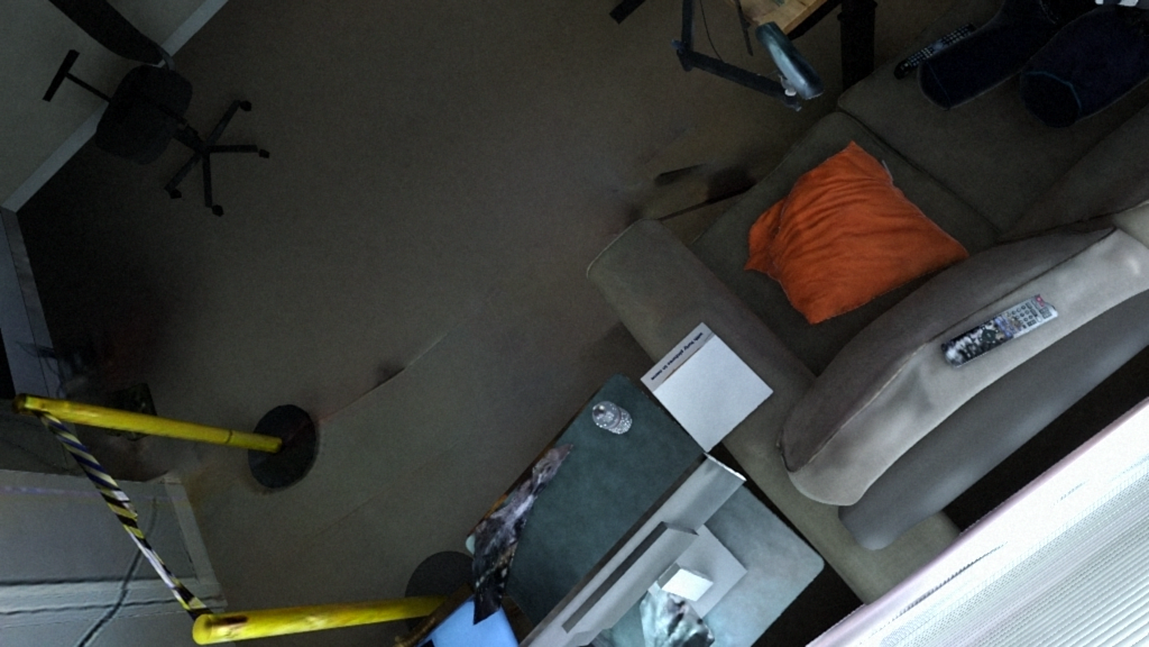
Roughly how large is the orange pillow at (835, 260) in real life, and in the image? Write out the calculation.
Actual size: about 38.2 cm
Endpoints: (791, 302), (905, 197)
Size in pixels = sqrt((905 - 791)^2 + (302 - 197)^2) = 155 px
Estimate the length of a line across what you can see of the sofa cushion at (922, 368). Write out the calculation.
Actual size: about 71.2 cm
Endpoints: (785, 469), (1117, 226)
Size in pixels = sqrt((1117 - 785)^2 + (469 - 226)^2) = 411 px
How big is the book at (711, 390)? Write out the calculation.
Actual size: about 22.7 cm
Endpoints: (673, 348), (739, 422)
Size in pixels = sqrt((739 - 673)^2 + (422 - 348)^2) = 99 px
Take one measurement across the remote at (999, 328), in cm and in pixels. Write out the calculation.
Actual size: about 20.0 cm
Endpoints: (944, 357), (1050, 303)
Size in pixels = sqrt((1050 - 944)^2 + (357 - 303)^2) = 119 px
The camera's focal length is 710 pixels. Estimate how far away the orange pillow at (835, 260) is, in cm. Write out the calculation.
Depth = focal length * actual size / size in pixels = 710 * 38.2 / 155 = 175.0 cm
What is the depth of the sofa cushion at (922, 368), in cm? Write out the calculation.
Depth = focal length * actual size / size in pixels = 710 * 71.2 / 411 = 123.0 cm
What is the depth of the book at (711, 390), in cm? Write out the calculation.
Depth = focal length * actual size / size in pixels = 710 * 22.7 / 99 = 162.8 cm
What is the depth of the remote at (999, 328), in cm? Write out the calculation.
Depth = focal length * actual size / size in pixels = 710 * 20.0 / 119 = 119.3 cm
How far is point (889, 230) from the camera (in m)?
1.66
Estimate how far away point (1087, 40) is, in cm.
153.8
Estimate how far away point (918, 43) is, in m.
1.94
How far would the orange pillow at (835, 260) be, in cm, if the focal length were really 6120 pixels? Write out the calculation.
Depth = focal length * actual size / size in pixels = 6120 * 38.2 / 155 = 1508.3 cm
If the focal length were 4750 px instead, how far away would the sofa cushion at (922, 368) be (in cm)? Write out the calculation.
Depth = focal length * actual size / size in pixels = 4750 * 71.2 / 411 = 822.9 cm
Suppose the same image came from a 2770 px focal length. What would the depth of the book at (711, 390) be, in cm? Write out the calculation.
Depth = focal length * actual size / size in pixels = 2770 * 22.7 / 99 = 635.1 cm
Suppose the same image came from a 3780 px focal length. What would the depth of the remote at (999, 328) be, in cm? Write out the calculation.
Depth = focal length * actual size / size in pixels = 3780 * 20.0 / 119 = 635.3 cm
